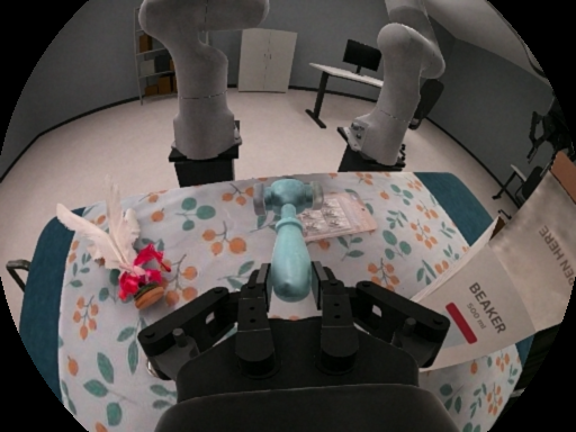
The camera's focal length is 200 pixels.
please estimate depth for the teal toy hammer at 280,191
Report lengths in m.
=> Around 0.195 m.
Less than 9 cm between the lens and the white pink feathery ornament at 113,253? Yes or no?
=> No.
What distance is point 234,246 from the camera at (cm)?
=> Around 29.6 cm.
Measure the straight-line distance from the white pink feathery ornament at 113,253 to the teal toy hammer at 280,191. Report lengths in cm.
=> Around 22.8 cm.
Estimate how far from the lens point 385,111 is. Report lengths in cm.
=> Around 44.2 cm.
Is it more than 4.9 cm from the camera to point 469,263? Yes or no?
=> Yes.
